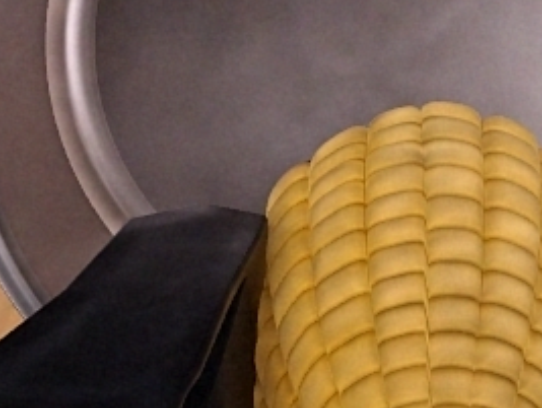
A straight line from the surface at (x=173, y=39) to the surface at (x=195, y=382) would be 87 millimeters long.
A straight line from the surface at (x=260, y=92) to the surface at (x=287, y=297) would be 70 millimeters long.
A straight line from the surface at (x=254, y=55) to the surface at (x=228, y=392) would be 81 millimeters long.
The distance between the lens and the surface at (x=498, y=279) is 78 millimeters.
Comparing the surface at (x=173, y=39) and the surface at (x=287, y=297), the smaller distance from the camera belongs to the surface at (x=287, y=297).
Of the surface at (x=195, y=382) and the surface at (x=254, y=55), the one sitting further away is the surface at (x=254, y=55).
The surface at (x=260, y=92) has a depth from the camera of 151 millimeters.
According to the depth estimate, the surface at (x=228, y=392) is 75 millimeters from the camera.
